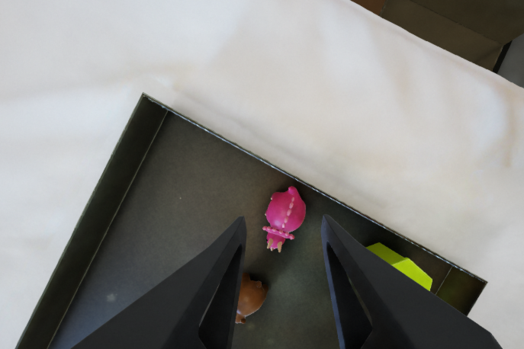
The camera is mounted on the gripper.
Q1. Tell me the along-axis distance from the gripper's tips to point (106, 172). Round it.
A1. Around 0.04 m to go.

Q2. Lateral shift needed to align the end effector with point (93, 309)? Round it.
A2. From here, 0.18 m to the left.

Q3. For this frame, decide whether the end effector is aligned with point (174, 164) to within 0.05 m. Write 1 for yes and 0 for no.
A3. 0

Q4. Point (106, 172), left or right of the fingertips, and how much? Round it.
A4. 0.13 m to the left, more or less.

Q5. camera to point (93, 309) distance pls
Round it.
A5. Its depth is about 0.18 m.

